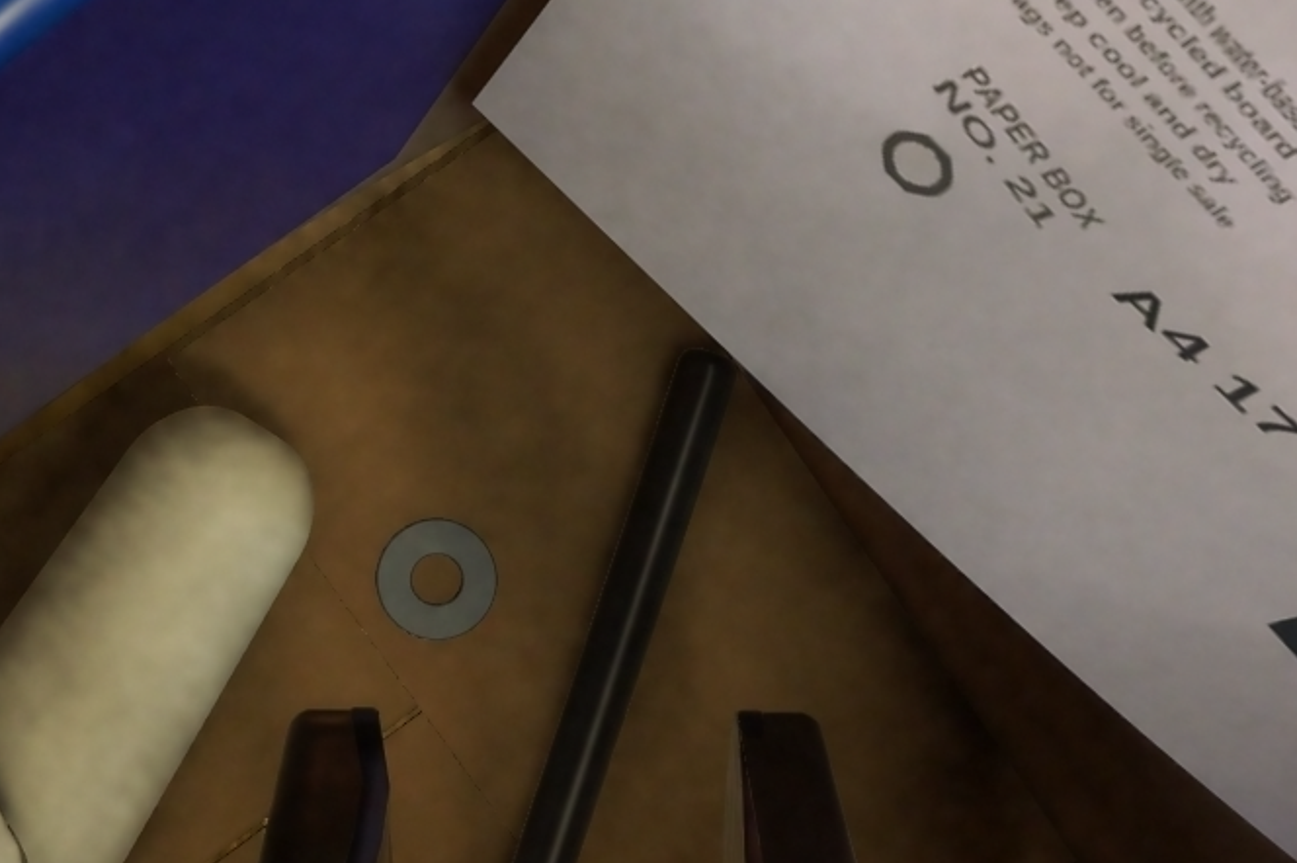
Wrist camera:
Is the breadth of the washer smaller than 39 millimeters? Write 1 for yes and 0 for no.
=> 1
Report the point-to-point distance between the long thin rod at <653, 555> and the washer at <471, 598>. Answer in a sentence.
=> A straight line from the long thin rod at <653, 555> to the washer at <471, 598> would be 30 millimeters long.
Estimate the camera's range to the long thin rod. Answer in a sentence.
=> The picture puts the long thin rod at a depth of 301 millimeters.
